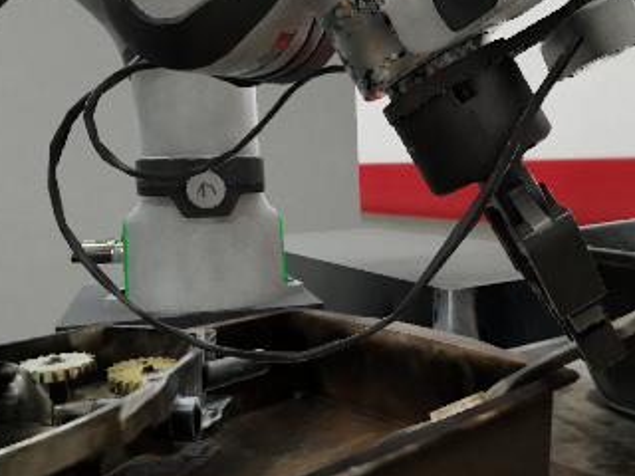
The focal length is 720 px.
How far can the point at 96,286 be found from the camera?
0.868 m

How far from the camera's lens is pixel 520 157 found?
13.75 inches

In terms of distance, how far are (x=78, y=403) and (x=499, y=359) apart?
0.241 metres

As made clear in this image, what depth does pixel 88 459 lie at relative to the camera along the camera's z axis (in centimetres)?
31.6

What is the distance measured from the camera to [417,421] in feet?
1.620

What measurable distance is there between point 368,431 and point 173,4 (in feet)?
0.991

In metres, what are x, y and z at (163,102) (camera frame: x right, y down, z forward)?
(-0.133, -0.121, 0.681)

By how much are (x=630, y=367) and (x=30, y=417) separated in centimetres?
37.9

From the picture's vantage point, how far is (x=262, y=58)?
16.24 inches

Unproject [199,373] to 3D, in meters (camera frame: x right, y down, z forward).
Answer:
(-0.063, 0.076, 0.419)

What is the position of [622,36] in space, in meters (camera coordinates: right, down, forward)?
(0.139, -0.093, 0.312)

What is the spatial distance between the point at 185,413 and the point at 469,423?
0.141 meters

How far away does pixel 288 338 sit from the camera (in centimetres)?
59.1

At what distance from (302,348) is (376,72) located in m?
0.288

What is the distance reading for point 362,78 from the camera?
1.216 feet

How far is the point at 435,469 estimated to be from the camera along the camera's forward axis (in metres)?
0.335

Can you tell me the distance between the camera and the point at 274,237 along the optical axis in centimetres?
73.5

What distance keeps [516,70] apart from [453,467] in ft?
0.665
